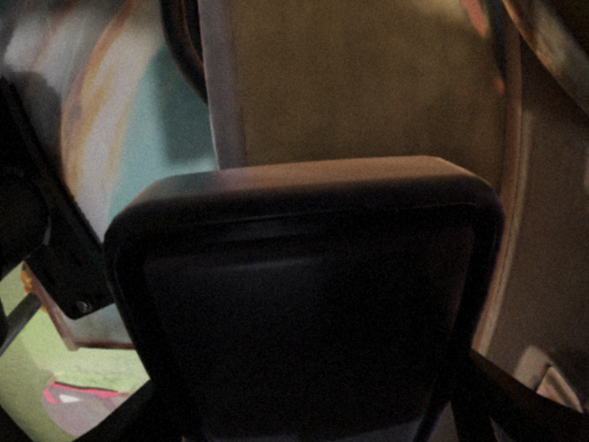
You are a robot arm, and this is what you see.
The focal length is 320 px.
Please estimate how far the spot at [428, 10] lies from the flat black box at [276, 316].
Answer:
Close to 0.111 m.
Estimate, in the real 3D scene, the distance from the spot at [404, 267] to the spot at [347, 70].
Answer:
Around 0.072 m.
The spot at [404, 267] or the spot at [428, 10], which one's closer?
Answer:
The spot at [404, 267] is in front.
